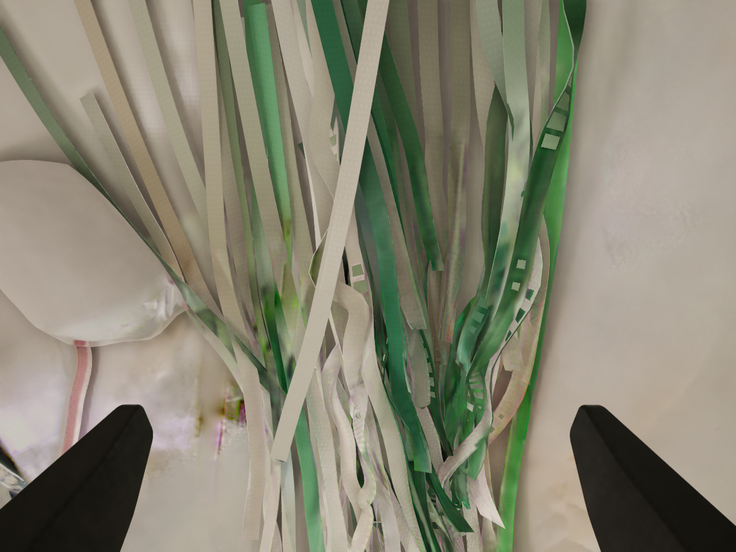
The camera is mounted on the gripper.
Input: How far to the side of the end effector does the green strip at 272,106 lie?
Output: 4.7 centimetres to the left
Input: Lateral shift needed to align the end effector with the rounded whitish blob?
Output: 15.8 centimetres to the left
Input: How far away along the pointing direction is the rounded whitish blob from the gripper fingertips?
Output: 15.6 centimetres
Input: does the white strip at 340,226 fall within 30 centimetres of gripper tips
Output: yes
